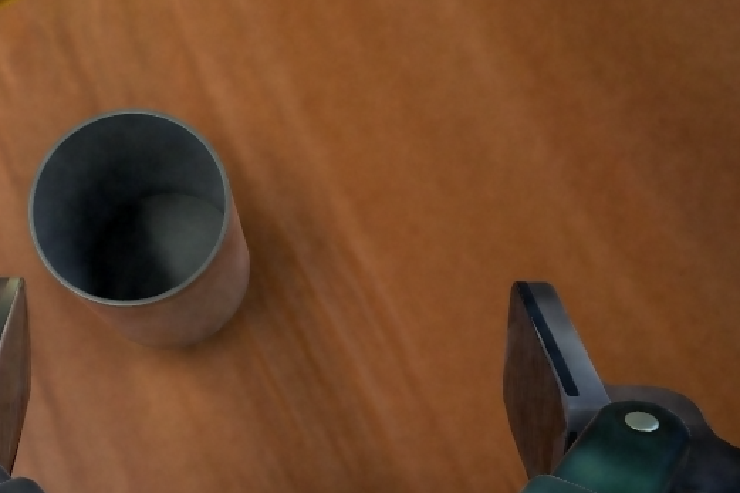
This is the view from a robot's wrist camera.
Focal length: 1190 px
Please say if the grey cylinder is on the left or right of the tool. left
Please say if the spot at (607,49) is on the left or right of the tool. right
Question for the scene: gripper goes 21 centimetres ahead in its facing direction — is the spot at (607,49) still beyond it? no
Teleop check — nudging the hand 7.1 centimetres forward, would it still be short of the grey cylinder? yes
